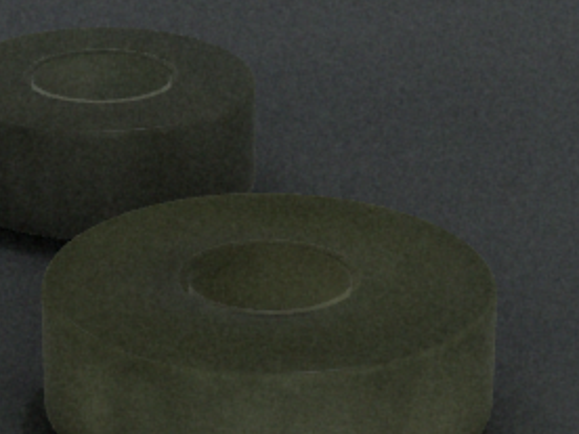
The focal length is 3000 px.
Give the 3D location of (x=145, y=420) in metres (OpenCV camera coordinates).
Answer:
(-0.018, 0.025, 0.370)

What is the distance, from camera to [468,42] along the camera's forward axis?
0.532 meters

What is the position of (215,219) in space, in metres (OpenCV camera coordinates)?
(-0.010, 0.000, 0.408)

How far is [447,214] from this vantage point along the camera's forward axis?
459 mm

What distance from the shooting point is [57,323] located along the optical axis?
37.9 cm

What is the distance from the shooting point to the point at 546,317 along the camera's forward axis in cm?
42.5

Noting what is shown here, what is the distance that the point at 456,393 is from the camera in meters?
0.377

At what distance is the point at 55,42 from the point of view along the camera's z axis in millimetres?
474

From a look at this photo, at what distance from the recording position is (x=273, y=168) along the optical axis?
476 mm

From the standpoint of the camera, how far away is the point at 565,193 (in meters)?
0.468
